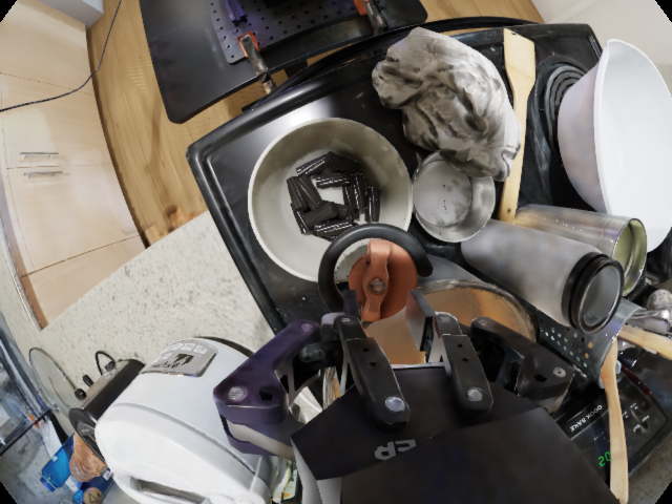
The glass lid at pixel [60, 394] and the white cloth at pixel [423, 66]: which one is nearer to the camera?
The white cloth.
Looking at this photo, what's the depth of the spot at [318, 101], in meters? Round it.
0.32 meters.
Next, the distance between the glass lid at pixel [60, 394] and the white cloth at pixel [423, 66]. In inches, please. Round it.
45 inches.
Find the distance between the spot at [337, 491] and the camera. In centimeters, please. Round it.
4 centimeters.
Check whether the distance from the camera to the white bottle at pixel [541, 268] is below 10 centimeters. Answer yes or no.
No.
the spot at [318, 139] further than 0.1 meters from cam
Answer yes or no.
Yes.
